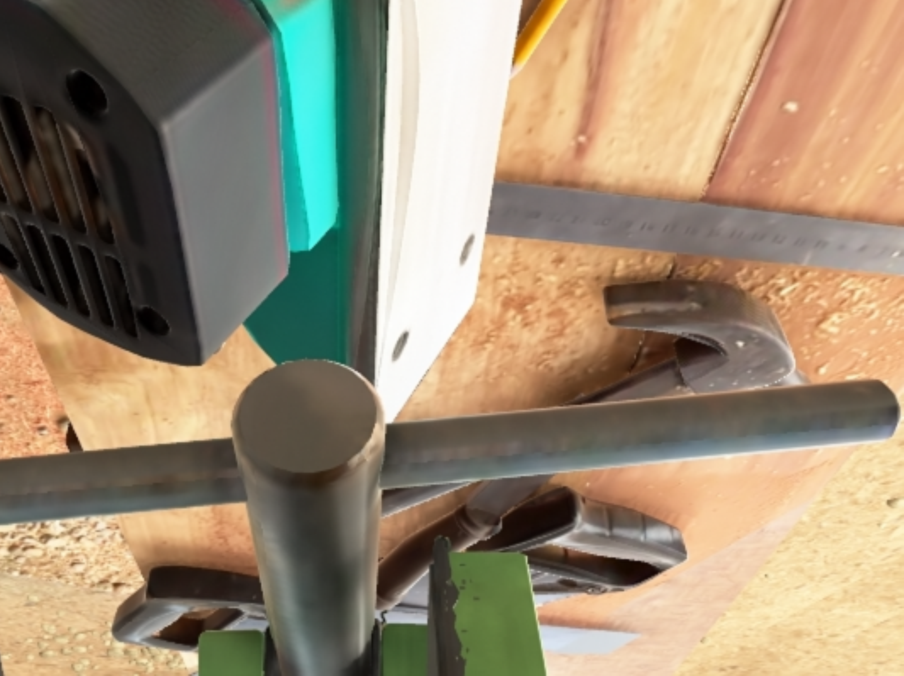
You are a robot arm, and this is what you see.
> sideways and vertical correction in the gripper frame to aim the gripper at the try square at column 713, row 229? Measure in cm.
16.7 right, 7.3 down
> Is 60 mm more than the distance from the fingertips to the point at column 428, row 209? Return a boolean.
false
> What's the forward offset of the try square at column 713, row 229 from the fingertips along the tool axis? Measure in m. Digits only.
0.286
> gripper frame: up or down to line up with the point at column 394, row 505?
down
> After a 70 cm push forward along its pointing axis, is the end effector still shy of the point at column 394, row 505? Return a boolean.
false
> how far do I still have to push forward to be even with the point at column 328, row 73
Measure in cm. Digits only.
11.0
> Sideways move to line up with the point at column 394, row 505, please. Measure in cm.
3.5 right
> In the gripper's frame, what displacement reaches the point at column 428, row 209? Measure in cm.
3.2 right, 1.1 down, 14.6 forward
